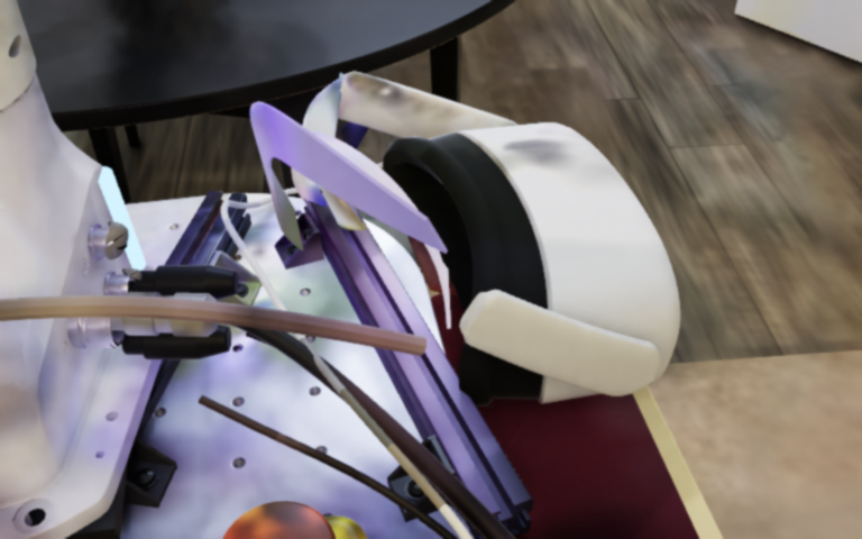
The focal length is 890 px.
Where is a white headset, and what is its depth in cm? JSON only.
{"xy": [537, 322], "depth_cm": 39.9}
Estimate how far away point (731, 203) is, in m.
1.87
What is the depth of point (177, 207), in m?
0.60
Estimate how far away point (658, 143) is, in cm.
204.6
